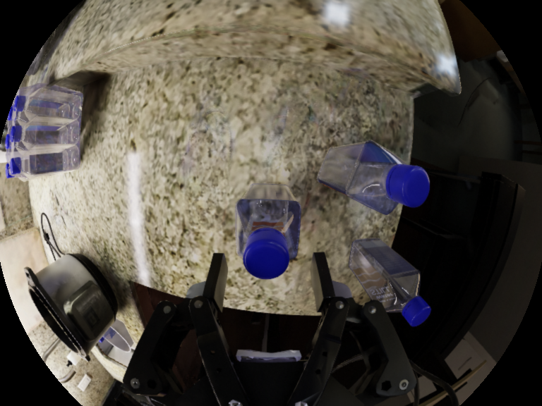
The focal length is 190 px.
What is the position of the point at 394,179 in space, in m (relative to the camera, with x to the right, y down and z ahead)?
(0.090, -0.017, 0.119)

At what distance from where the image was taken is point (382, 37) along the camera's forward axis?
13.8 cm

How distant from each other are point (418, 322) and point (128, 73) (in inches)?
24.11

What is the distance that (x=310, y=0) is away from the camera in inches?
5.06

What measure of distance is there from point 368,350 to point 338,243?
0.25 metres

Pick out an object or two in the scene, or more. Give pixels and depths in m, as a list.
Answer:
- pressure cooker (94, 309): 0.250 m
- water bottle (383, 286): 0.195 m

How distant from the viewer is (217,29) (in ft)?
0.48

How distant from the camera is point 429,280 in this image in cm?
76.8

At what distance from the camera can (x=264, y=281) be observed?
33.4 centimetres

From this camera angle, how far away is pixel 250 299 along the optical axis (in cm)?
34.4

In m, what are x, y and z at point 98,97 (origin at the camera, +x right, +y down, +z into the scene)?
(-0.378, -0.231, 0.250)

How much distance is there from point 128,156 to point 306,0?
375mm

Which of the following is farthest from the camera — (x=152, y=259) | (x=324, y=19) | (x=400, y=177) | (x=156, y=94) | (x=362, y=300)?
(x=362, y=300)

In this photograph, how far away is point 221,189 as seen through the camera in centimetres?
29.7

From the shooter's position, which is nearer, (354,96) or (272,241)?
(272,241)

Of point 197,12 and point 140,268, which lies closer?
point 197,12

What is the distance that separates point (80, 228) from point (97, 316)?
0.23 meters

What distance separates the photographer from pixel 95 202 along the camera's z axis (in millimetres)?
301
